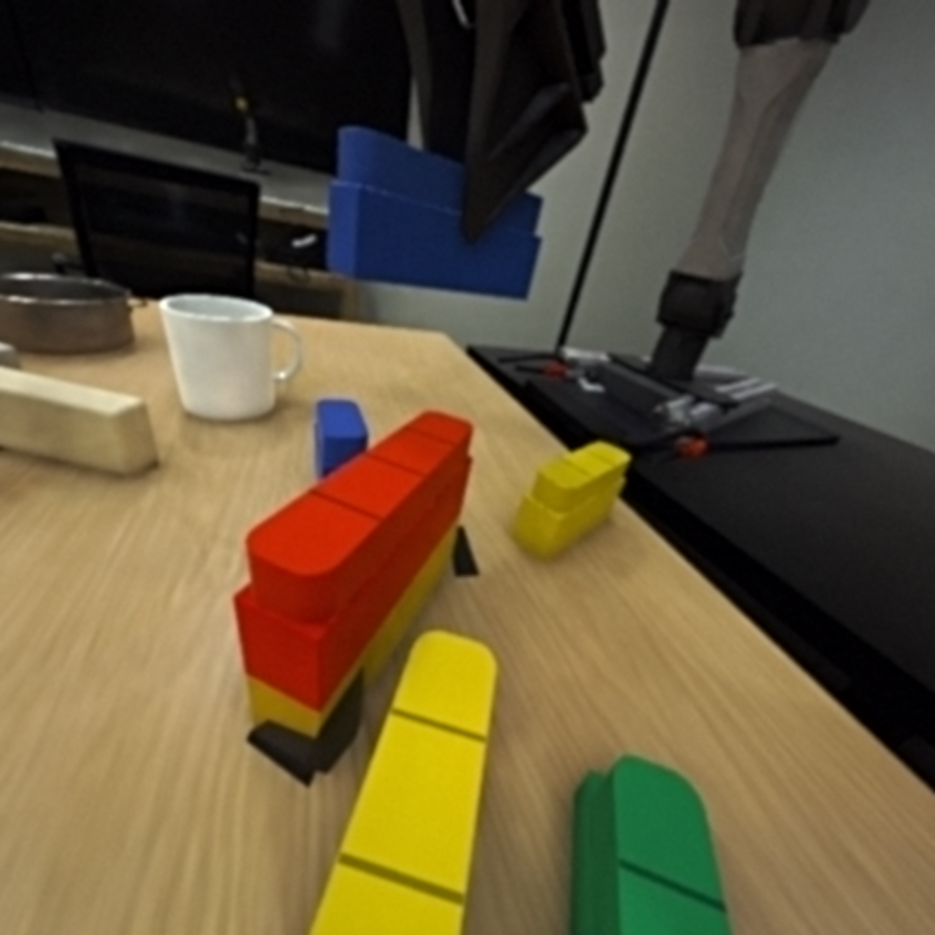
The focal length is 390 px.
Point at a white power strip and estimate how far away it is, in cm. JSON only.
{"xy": [70, 417], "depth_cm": 24.4}
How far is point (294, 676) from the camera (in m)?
0.121
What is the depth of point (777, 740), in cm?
18.8
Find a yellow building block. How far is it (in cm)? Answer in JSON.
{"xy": [424, 890], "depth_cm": 8.3}
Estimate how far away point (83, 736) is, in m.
0.141
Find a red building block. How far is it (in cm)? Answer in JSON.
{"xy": [373, 541], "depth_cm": 12.3}
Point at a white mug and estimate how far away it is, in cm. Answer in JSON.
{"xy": [241, 355], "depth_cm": 32.4}
